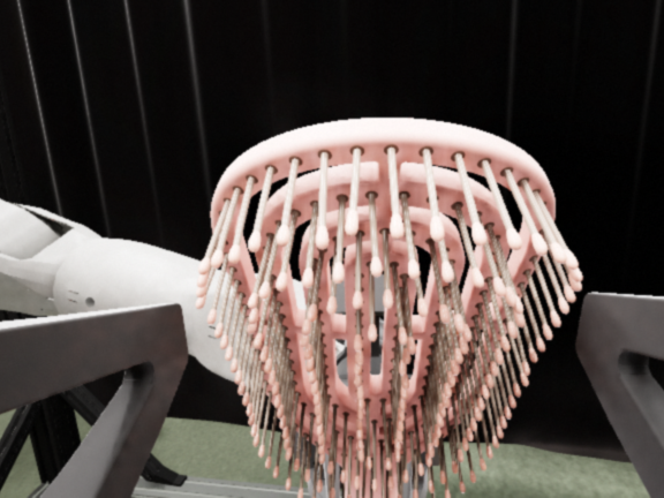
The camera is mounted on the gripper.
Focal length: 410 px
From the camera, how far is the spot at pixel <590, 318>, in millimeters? 82 mm
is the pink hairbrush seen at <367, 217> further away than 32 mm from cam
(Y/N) Y
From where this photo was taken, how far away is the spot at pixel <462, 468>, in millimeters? 1258 mm
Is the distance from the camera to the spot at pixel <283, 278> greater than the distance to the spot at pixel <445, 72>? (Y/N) N
